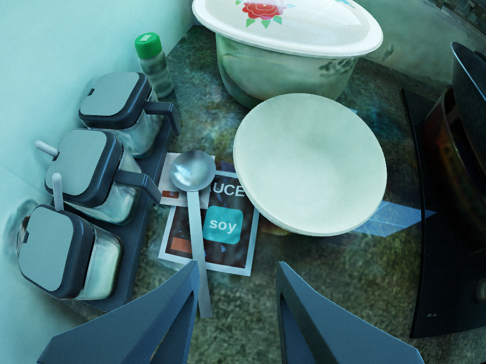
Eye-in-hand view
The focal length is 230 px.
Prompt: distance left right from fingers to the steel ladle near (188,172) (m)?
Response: 0.063 to the left

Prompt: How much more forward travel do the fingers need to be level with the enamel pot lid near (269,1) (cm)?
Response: 18.4

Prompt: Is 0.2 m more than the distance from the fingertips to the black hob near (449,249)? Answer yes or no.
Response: No

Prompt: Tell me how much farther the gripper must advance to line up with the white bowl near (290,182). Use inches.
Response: 6.9

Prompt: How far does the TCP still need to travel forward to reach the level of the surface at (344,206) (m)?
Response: 0.134

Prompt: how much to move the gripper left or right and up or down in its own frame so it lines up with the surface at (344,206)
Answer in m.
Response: 0.117 to the right, 0.037 down

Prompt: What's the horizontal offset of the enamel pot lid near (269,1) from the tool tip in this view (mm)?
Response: 32 to the right

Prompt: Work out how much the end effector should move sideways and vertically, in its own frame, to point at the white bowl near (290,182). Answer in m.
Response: 0.060 to the right, 0.024 down

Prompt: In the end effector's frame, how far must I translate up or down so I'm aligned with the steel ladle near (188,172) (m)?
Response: 0.014 down

